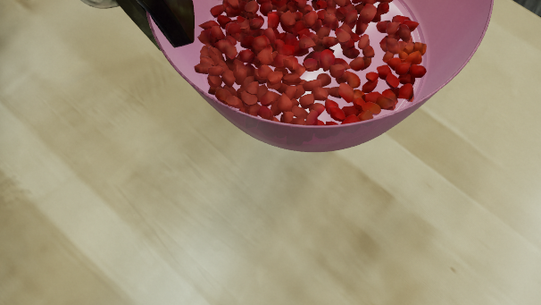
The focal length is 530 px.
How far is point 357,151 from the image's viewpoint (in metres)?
0.30

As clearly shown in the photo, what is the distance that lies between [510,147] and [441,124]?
3.9cm

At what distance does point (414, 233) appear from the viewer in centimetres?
27.8

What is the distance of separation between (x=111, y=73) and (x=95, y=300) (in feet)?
0.44

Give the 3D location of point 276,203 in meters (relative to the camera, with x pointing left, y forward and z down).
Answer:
(-0.003, 0.288, 0.028)

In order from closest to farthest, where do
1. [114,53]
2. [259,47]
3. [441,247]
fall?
[259,47] < [441,247] < [114,53]

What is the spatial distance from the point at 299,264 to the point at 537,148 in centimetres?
14.9

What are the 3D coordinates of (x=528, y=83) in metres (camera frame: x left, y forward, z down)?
(-0.152, 0.312, -0.040)

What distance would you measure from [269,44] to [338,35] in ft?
0.10

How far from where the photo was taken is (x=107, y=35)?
0.34 m

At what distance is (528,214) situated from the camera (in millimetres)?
280

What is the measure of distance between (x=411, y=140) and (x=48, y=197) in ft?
0.67

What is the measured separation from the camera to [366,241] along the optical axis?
0.28 meters

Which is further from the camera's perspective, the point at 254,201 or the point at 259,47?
the point at 254,201

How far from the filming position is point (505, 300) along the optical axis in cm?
26.3

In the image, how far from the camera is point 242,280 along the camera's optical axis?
0.27m

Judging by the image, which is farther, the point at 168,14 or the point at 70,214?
the point at 70,214

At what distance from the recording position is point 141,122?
12.23 inches

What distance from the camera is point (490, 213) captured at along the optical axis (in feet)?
0.92

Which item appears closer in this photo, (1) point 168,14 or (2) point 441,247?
(1) point 168,14

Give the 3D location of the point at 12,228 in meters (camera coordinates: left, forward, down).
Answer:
(0.139, 0.287, 0.041)

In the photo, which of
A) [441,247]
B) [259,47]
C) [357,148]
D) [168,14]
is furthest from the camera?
[357,148]

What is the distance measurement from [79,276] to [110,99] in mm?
105
